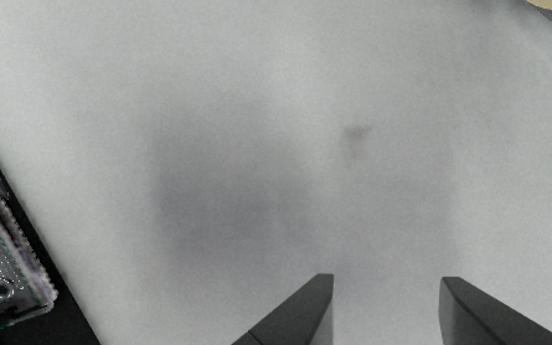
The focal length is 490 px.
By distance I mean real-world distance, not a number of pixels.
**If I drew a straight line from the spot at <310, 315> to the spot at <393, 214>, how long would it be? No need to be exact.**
Straight line: 13 cm.

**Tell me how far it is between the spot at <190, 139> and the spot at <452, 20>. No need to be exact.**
About 11 cm apart.

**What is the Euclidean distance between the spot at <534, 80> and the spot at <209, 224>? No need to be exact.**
Roughly 15 cm in a straight line.

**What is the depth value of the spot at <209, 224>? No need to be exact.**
I'd say 20 cm.

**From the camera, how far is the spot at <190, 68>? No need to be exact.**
About 18 cm from the camera.

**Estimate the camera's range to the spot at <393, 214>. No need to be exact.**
It's roughly 21 cm from the lens.

